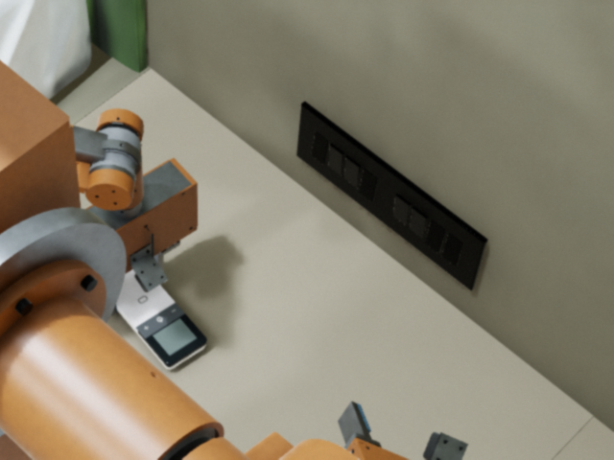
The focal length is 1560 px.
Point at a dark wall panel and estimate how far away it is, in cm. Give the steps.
Position in the image: (394, 189)
Endpoints: (299, 125), (480, 266)
Size in the image = sqrt((480 - 299)**2 + (266 - 125)**2) = 229 px
Physical size ~ 26.7 cm
Distance from the camera = focal length * physical size / size in the image = 1560 * 26.7 / 229 = 181.9 cm
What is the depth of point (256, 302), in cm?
178.4
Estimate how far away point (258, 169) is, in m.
1.893
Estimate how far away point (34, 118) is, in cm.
84.5
